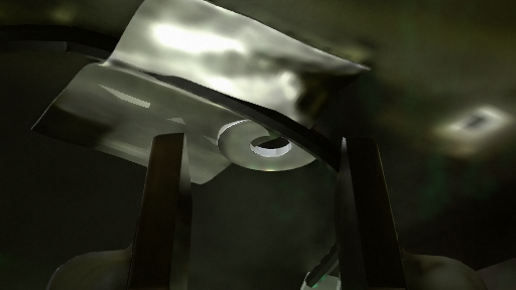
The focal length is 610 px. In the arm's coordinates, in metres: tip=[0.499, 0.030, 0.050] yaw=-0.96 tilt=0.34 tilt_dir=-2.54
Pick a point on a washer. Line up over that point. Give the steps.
Washer: pixel (268, 159)
Where the gripper would land: (263, 137)
Offset right in the picture ≈ 0.001 m
Offset up in the picture ≈ -0.004 m
Picture right, in the arm's axes = (cos(yaw), sin(yaw)) = (cos(-0.96), sin(-0.96)) = (0.574, -0.819)
Picture up, in the arm's axes = (-sin(yaw), cos(yaw)) = (0.819, 0.574)
Move = offset right × picture right + offset up × picture up = 0.001 × (0.574, -0.819) + (-0.004) × (0.819, 0.574) = (-0.003, -0.003) m
New position = tip + move = (0.499, 0.030) + (-0.003, -0.003) = (0.496, 0.027) m
Distance to move = √((-0.003)² + (-0.003)²) = 0.004 m
Already lined up (within 0.02 m)? 0.004 < 0.02, so yes
